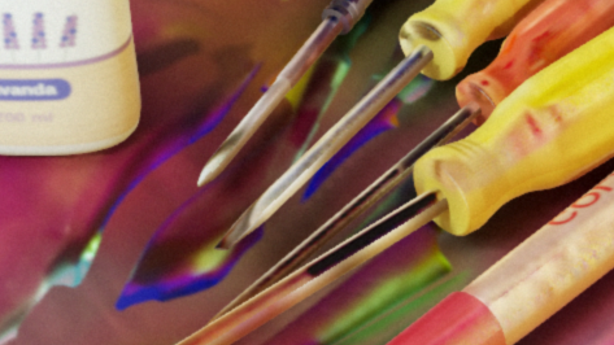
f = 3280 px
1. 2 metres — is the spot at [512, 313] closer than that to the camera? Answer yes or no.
Yes.
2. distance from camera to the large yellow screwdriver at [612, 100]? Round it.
0.92 metres.
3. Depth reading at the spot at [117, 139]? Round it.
0.95 metres.
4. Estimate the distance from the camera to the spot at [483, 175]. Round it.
0.91 metres.
